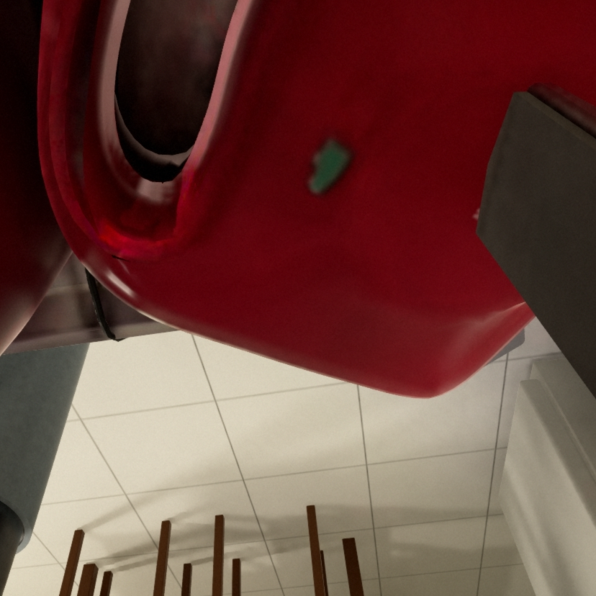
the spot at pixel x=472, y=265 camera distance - 7 inches
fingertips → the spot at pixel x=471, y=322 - 5 inches
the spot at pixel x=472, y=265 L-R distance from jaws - Right 3 inches
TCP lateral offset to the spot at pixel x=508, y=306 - Right 4 inches
